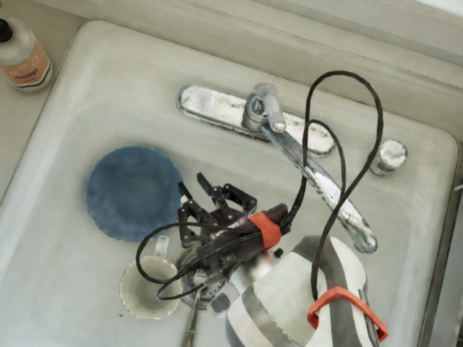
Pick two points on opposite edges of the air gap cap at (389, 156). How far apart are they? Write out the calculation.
Actual span ≈ 6.7 cm
Edge pixels: (373, 173), (403, 143)
Span in pixels = √((403 - 373)² + (173 - 143)²) = 42 px
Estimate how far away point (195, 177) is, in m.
0.970
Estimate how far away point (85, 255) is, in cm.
92.9
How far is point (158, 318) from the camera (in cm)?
77.6
